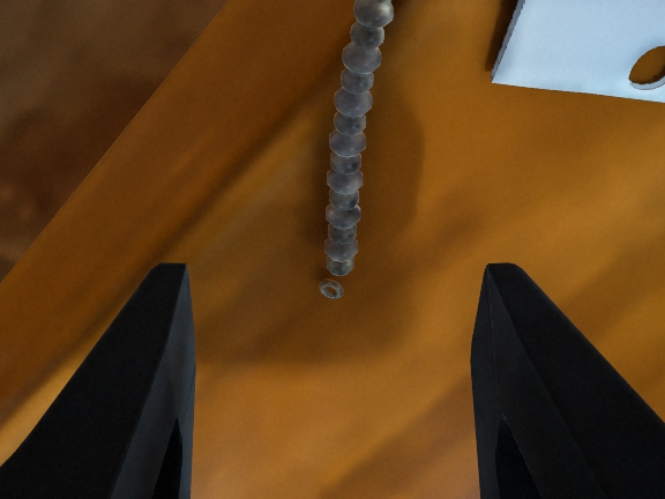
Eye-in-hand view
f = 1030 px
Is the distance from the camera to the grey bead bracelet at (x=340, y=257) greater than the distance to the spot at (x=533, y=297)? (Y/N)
Y
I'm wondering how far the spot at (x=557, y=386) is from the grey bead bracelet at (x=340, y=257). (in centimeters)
4.7 cm
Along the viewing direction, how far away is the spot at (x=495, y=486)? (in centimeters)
9.5 cm
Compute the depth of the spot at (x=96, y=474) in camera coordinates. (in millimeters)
66 mm
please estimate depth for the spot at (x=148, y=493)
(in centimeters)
7.7 cm
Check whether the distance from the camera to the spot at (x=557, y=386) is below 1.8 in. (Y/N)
N
